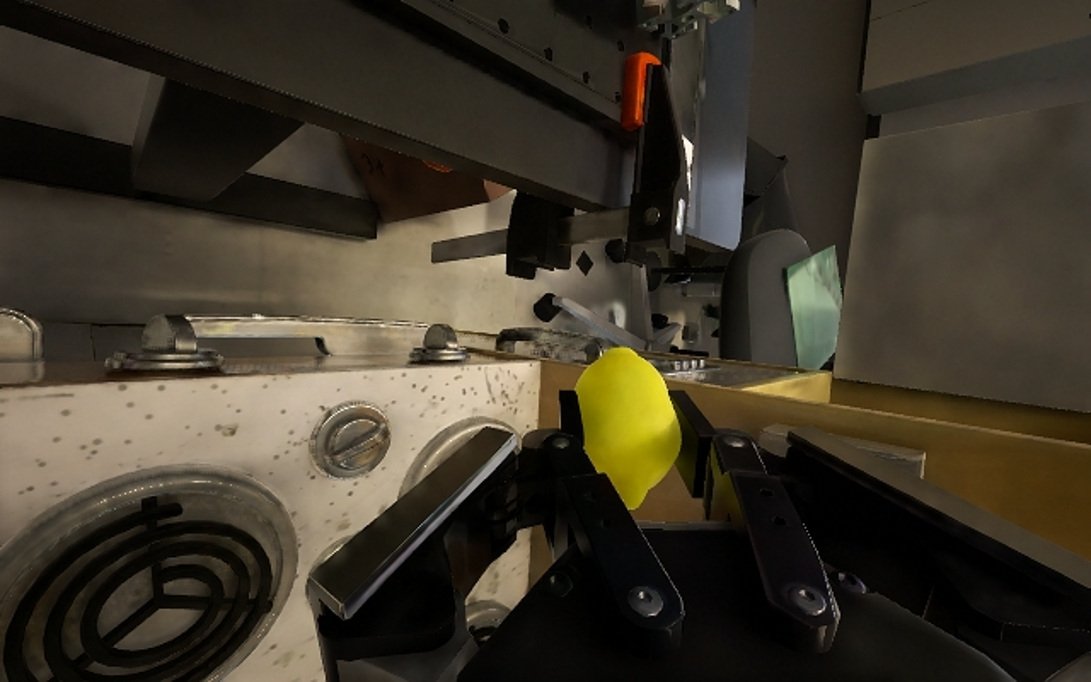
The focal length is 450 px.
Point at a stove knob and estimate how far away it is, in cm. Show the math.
Pixel: (350, 435)
Opposite edges: (330, 435), (379, 451)
Apparent size = √((379 − 330)² + (451 − 435)²) = 52 px
Physical size ≈ 3.5 cm
Depth = focal length × physical size ÷ apparent size = 450 × 3.5 ÷ 52 = 30.3 cm
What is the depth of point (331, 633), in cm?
7.2
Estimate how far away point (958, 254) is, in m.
0.42
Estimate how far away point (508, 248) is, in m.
0.30
